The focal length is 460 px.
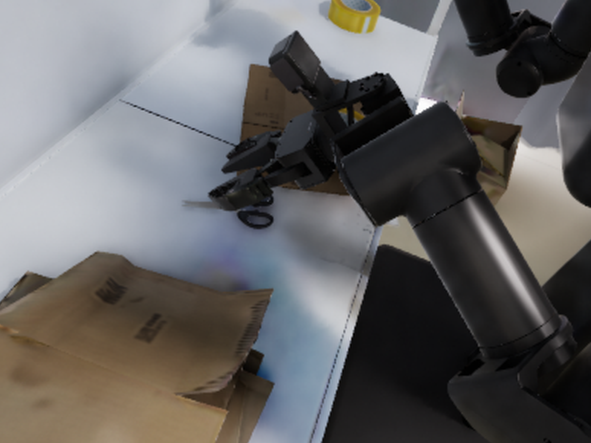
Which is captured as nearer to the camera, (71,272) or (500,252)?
(500,252)

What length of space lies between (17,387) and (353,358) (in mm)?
599

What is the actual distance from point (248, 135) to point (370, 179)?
1.437 ft

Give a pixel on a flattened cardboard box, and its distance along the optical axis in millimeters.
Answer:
[142,423], 404 millimeters

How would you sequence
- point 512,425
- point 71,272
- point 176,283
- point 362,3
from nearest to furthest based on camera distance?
1. point 512,425
2. point 71,272
3. point 176,283
4. point 362,3

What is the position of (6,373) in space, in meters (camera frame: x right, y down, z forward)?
(-0.232, 0.122, 0.411)

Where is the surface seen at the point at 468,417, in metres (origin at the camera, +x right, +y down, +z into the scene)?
(0.148, 0.166, 0.389)

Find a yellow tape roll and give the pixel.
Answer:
(348, 14)

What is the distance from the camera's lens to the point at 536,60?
0.660 meters

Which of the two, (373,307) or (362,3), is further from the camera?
(362,3)

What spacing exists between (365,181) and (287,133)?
0.586ft

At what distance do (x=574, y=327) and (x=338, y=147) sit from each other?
41.0 centimetres

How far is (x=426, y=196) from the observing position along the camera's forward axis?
1.284 ft

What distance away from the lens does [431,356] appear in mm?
916

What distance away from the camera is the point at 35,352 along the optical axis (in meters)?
0.428

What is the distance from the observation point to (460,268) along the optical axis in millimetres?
384

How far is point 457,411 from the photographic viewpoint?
85.4cm

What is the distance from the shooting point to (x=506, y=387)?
34.3 centimetres

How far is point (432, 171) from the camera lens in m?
0.389
